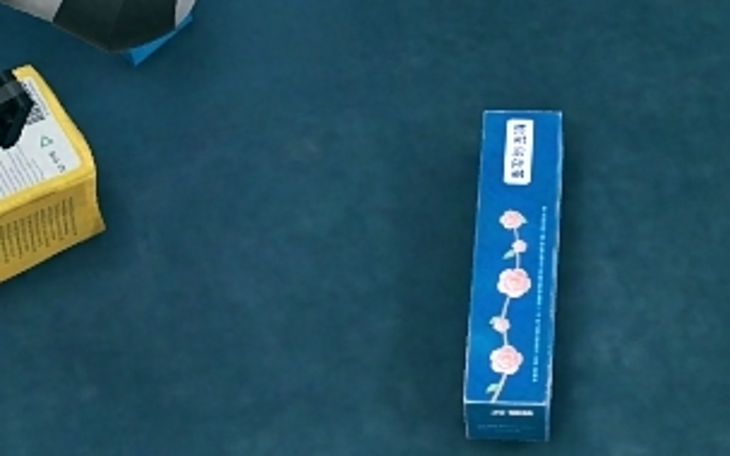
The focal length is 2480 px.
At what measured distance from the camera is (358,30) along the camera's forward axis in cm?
170.2

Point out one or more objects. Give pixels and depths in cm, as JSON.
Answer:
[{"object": "long blue box", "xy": [503, 306], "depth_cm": 152.5}]

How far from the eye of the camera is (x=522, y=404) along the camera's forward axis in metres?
1.490

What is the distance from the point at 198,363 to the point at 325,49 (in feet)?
0.827

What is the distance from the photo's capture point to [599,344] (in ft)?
5.137

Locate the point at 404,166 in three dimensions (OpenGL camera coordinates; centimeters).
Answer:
(2.6, 4.1, -164.3)

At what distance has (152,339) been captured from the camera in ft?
5.220

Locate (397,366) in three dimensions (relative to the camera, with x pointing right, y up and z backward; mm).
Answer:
(20, -87, -1568)

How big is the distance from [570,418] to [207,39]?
1.250 ft

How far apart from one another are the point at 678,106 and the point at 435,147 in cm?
16.3

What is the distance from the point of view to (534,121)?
5.220 ft

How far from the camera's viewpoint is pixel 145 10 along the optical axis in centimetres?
123.3

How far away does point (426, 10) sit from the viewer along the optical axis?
5.595 feet

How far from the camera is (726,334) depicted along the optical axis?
1.562 metres
